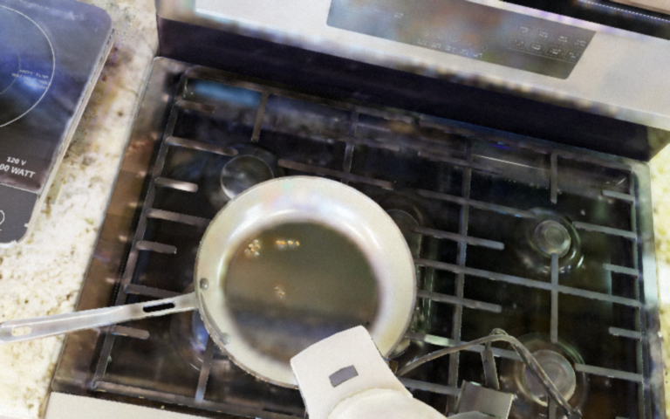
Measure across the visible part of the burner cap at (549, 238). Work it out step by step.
Physical size ~ 5.2 cm
Edges: (534, 238), (569, 238)
Apparent size = 569 - 534 = 35 px
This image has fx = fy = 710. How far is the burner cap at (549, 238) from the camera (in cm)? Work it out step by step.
Distance from the camera = focal length * physical size / apparent size = 710 * 5.2 / 35 = 105.5 cm
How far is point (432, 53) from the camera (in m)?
0.91
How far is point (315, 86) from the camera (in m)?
1.04
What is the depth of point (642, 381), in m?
0.92
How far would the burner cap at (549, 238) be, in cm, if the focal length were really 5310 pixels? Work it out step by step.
Distance from the camera = focal length * physical size / apparent size = 5310 * 5.2 / 35 = 788.9 cm
